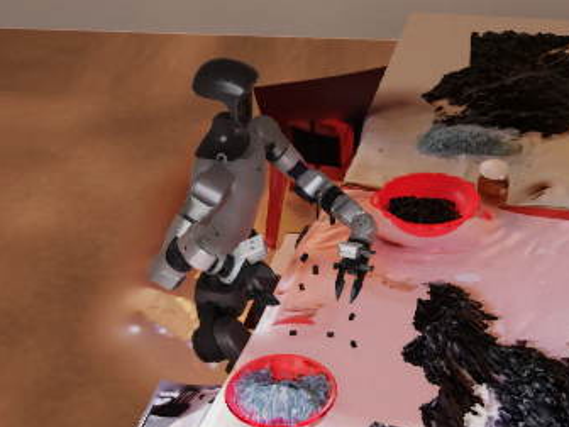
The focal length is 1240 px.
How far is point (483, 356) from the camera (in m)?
2.621
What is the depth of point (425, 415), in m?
2.468
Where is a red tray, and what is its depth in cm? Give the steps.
Location: (288, 363)
Opposite edges: (223, 392), (336, 392)
Apparent size = 336 − 223 = 113 px
Real size ≈ 23.3 cm
Depth = focal length × real size / apparent size = 1240 × 23.3 / 113 = 255.7 cm
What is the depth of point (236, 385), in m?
2.566
